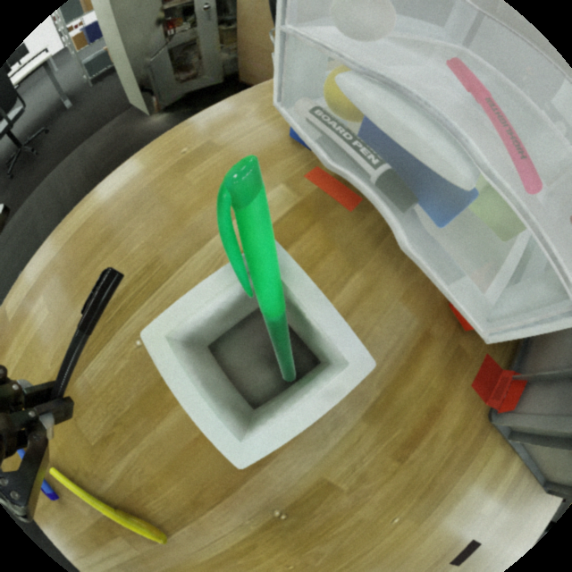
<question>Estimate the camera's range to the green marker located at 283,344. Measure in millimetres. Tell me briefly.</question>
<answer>Estimated at 123 millimetres.</answer>
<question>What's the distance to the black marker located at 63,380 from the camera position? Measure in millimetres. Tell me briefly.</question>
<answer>Maybe 120 millimetres.</answer>
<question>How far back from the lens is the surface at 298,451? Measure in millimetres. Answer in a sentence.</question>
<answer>It's about 157 millimetres away.</answer>
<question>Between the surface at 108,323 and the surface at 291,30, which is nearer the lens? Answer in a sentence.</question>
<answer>The closer one is the surface at 291,30.</answer>
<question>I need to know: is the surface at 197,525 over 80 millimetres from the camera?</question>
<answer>Yes</answer>
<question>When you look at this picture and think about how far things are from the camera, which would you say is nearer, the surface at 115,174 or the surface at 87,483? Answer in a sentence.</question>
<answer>Pretty sure it's the surface at 87,483.</answer>
